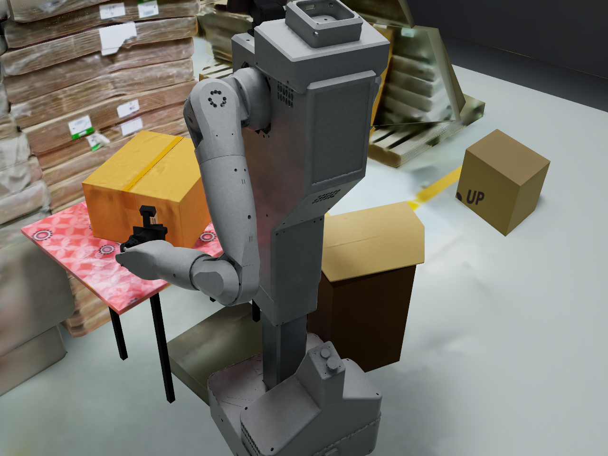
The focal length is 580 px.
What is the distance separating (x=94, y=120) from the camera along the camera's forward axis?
2.258 m

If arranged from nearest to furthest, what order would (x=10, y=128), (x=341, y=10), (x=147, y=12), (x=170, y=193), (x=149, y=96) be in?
1. (x=341, y=10)
2. (x=170, y=193)
3. (x=10, y=128)
4. (x=147, y=12)
5. (x=149, y=96)

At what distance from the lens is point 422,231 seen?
2.421 m

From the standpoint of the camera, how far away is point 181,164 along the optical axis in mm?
2057

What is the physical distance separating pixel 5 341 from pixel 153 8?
56.68 inches

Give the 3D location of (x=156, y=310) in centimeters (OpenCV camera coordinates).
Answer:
(-53.5, 30.1, 210.4)

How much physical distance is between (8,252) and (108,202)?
1.734 ft

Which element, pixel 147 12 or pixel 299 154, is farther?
pixel 147 12

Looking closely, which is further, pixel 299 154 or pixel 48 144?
pixel 48 144

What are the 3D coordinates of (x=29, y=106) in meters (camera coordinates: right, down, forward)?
(-0.972, -0.430, 2.055)

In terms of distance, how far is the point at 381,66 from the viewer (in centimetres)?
132.7

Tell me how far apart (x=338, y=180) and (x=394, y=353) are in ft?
4.533

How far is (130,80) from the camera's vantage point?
231.6 cm

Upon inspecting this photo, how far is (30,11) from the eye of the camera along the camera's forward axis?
1.857 meters

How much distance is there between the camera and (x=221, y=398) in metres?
2.146

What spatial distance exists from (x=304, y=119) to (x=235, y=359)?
146.6cm

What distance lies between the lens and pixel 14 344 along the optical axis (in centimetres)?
235.9
